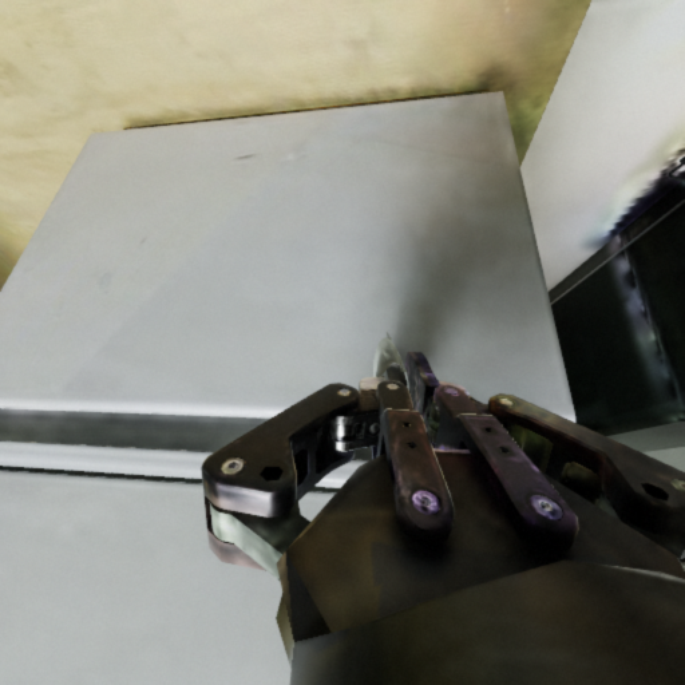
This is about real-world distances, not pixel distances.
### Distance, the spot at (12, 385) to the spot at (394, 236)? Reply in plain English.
Between the spot at (12, 385) and the spot at (394, 236), the distance is 264 millimetres.

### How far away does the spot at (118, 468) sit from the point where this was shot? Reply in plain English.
The spot at (118, 468) has a depth from the camera of 187 millimetres.

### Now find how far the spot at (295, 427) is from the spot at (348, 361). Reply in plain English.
The Euclidean distance from the spot at (348, 361) to the spot at (295, 427) measures 97 millimetres.

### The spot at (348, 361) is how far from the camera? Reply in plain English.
The estimated depth of the spot at (348, 361) from the camera is 193 millimetres.

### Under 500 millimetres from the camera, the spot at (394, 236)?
Yep

